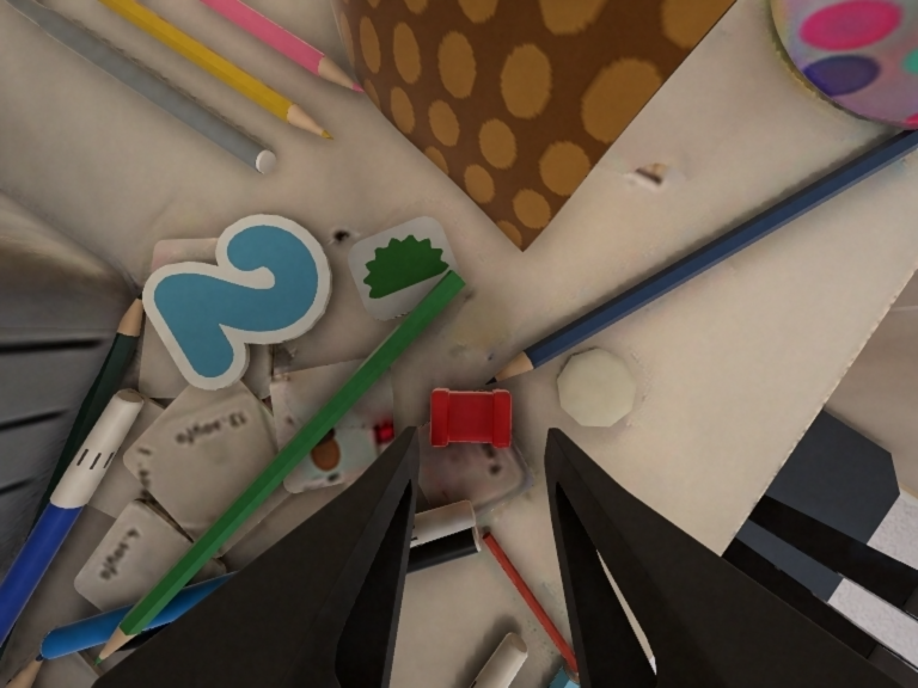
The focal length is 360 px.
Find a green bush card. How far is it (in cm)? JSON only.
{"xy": [404, 278], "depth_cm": 12.6}
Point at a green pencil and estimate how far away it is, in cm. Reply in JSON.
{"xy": [126, 632], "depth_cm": 11.2}
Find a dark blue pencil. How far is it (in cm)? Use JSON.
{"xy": [836, 184], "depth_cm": 11.8}
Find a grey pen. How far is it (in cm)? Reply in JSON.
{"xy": [86, 40], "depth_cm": 12.6}
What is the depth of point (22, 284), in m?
0.097
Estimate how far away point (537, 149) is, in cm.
8.5
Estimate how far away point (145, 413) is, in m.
0.127
